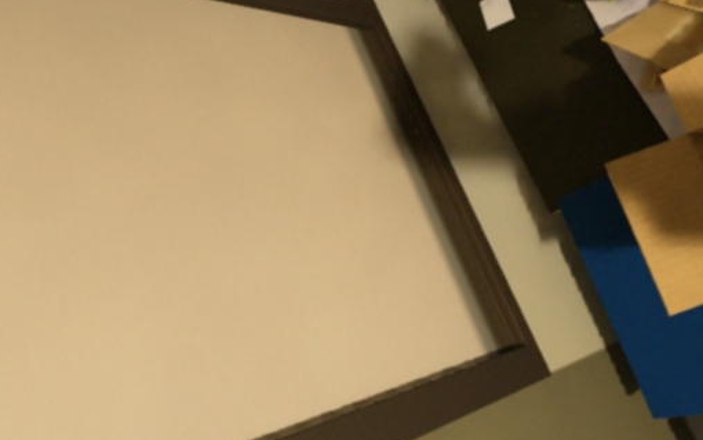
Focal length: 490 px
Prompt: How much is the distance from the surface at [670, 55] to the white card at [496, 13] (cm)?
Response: Around 35.0cm, point to point.

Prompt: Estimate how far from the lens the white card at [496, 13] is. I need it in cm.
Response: Roughly 82.6cm from the viewpoint.

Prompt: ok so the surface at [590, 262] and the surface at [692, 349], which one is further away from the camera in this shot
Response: the surface at [590, 262]

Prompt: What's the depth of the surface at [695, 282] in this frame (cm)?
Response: I'd estimate 40.9cm.

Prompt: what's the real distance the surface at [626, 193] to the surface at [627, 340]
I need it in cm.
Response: The distance is about 31.0cm.

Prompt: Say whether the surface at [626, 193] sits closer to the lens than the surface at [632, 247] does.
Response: yes

